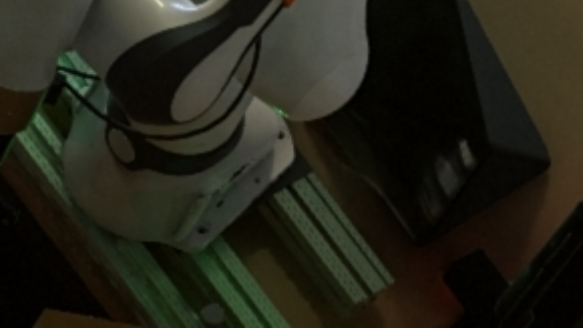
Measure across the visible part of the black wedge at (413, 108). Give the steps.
True size ~ 16.8 cm
Edge pixels: (343, 146), (500, 62)
Size in the image = sqrt((500 - 343)**2 + (146 - 62)**2) = 178 px
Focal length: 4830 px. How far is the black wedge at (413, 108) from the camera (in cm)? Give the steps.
Depth = focal length * true size / size in the image = 4830 * 16.8 / 178 = 455.9 cm
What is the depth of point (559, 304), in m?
5.23
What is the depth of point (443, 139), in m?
4.43
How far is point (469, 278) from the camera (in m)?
4.52
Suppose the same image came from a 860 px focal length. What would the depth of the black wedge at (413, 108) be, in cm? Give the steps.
Depth = focal length * true size / size in the image = 860 * 16.8 / 178 = 81.2 cm
